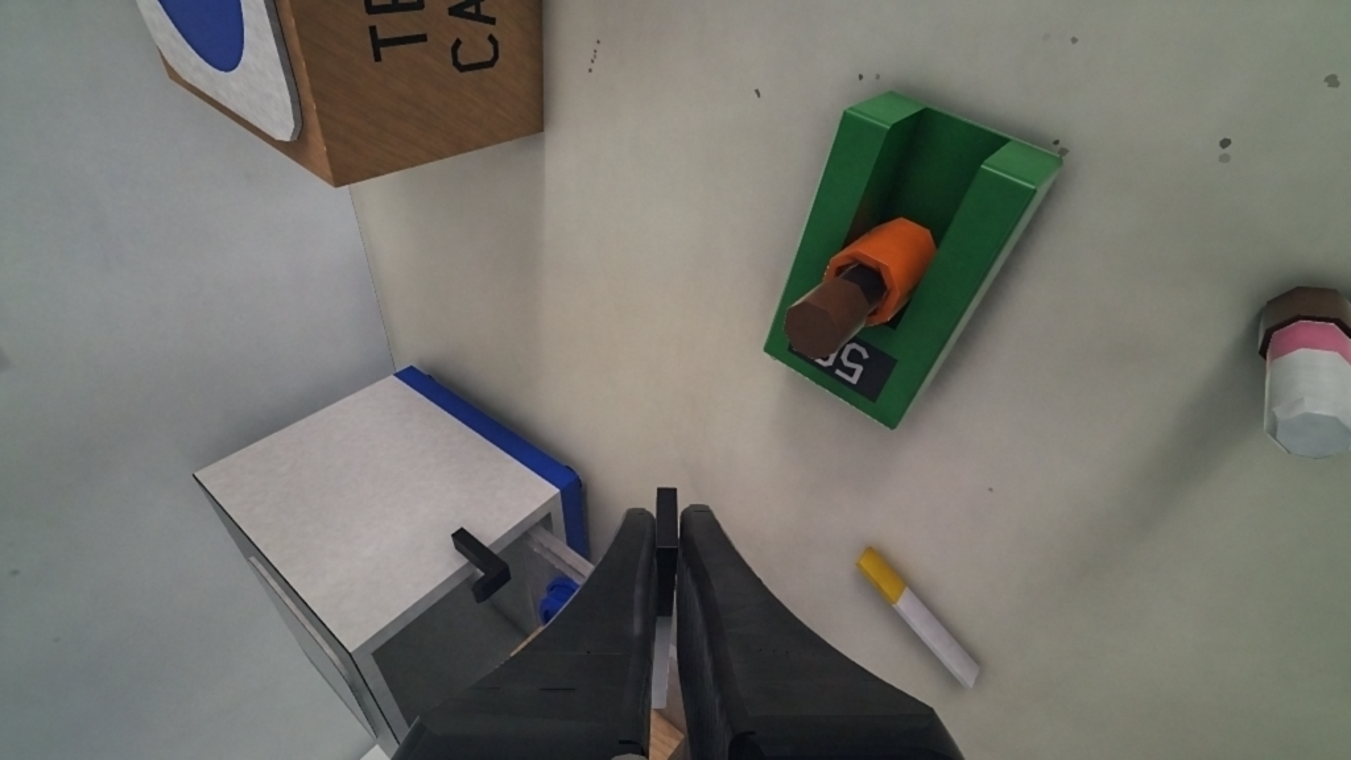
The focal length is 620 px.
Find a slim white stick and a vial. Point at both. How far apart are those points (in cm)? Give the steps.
Slim white stick: pixel (941, 644), depth ≈ 27.9 cm
Vial: pixel (848, 312), depth ≈ 16.3 cm
Offset in the image plane ≈ 15.6 cm
Depth offset = 27.9 - 16.3 = 11.6 cm
Straight-line distance = √(offset in the image plane² + depth offset²) = √(15.6² + 11.6²) = 19.4 cm
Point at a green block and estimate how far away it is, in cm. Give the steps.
Pixel: (933, 172)
Edges: (806, 378), (964, 118)
Apparent size = √((964 - 806)² + (378 - 118)²) = 304 px
Actual size ≈ 9.4 cm
Distance = focal length × actual size / apparent size = 620 × 9.4 / 304 = 19.2 cm
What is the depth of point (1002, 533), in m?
0.243
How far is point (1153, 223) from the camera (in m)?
0.167
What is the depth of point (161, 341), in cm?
40.8
